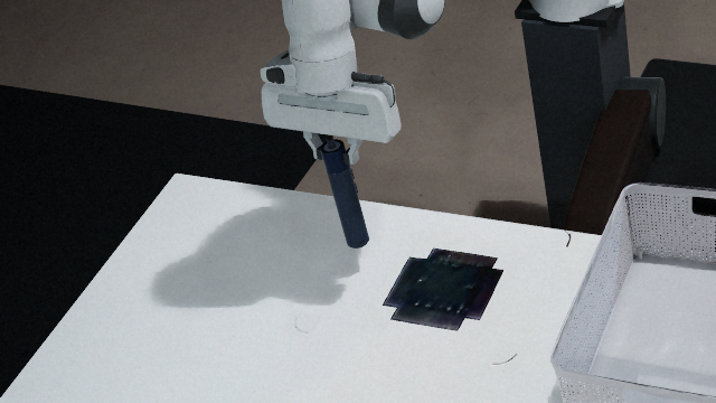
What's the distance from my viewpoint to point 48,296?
Around 329 cm
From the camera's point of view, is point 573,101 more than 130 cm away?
Yes
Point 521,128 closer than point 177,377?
No
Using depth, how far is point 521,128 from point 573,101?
Around 94 cm
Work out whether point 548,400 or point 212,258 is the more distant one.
Point 212,258
